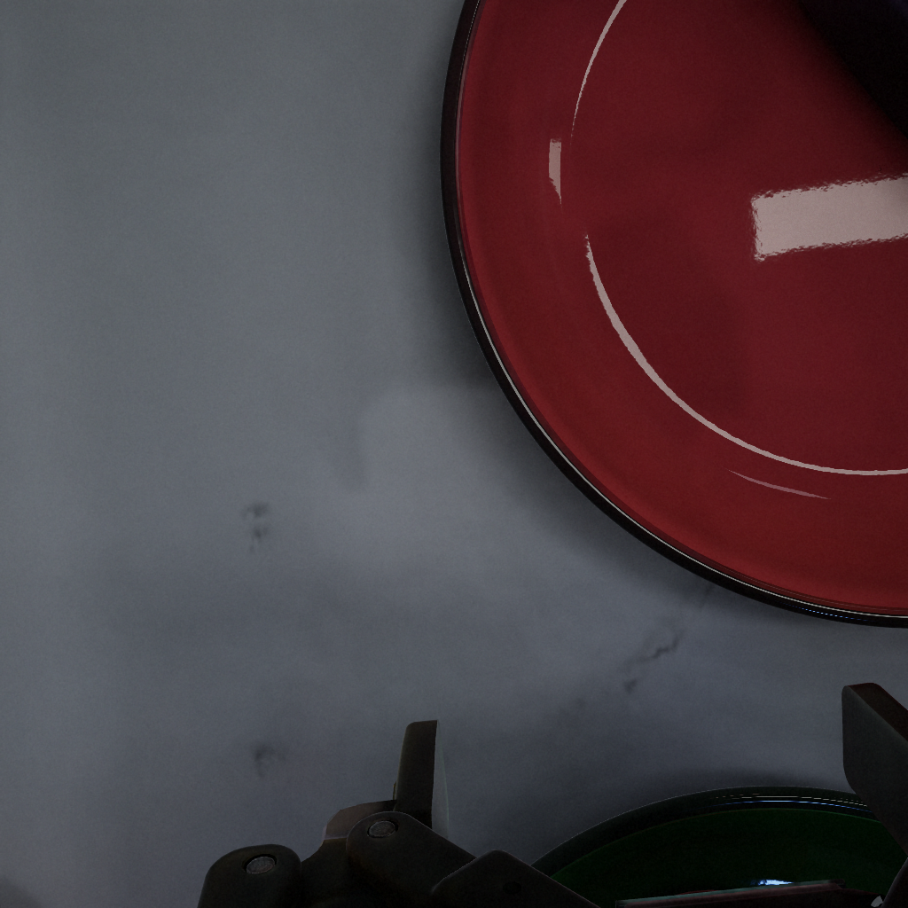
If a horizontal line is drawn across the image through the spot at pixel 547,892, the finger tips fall above it.
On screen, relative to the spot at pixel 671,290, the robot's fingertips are lower.
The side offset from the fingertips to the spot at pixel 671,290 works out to 2.3 cm right.
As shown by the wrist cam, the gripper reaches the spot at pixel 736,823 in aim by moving down.
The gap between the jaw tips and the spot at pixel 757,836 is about 10.1 cm.
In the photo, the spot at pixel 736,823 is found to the right of the gripper.
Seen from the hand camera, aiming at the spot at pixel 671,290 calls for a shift up.
